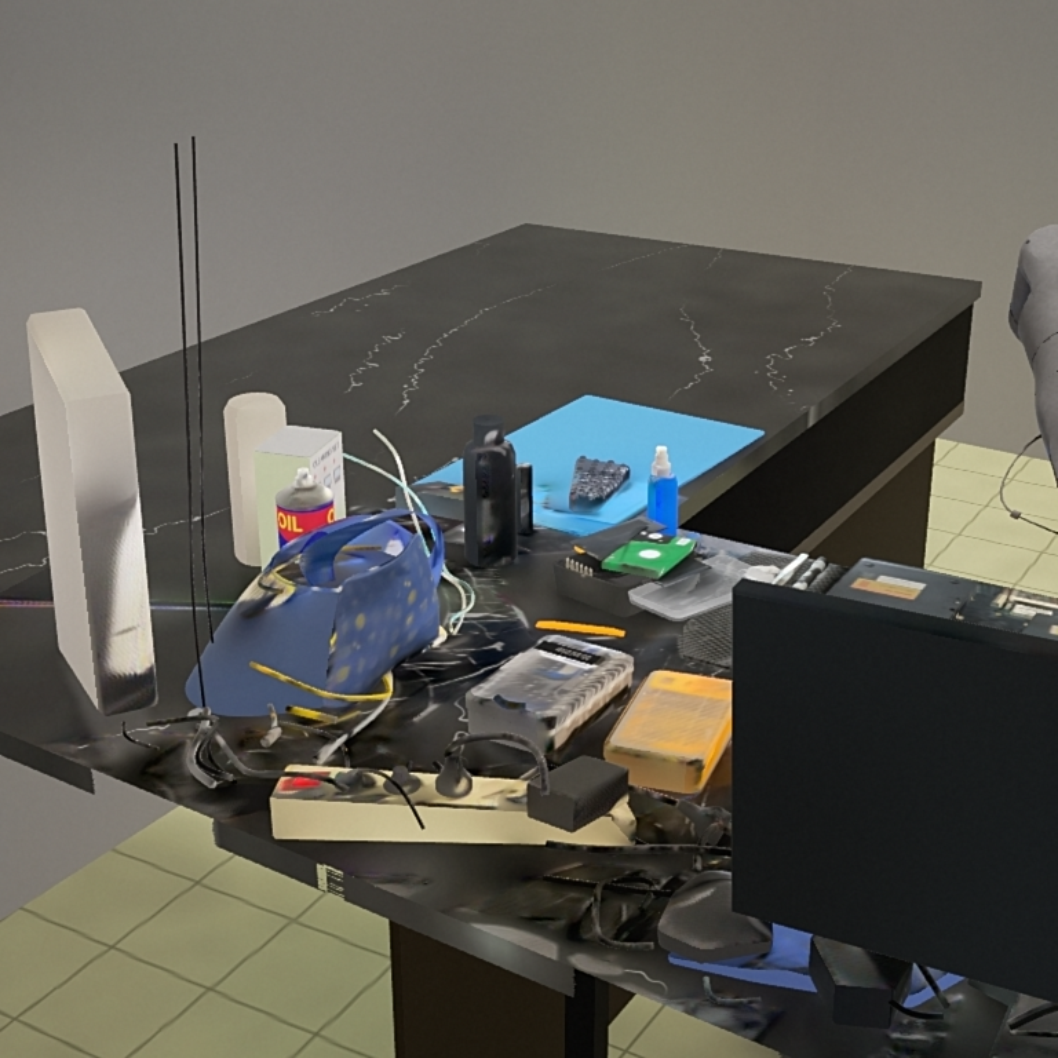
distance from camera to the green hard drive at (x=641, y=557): 6.7 ft
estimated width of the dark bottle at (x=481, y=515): 0.2 ft
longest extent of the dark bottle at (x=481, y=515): 0.6 ft
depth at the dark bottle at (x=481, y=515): 7.0 ft
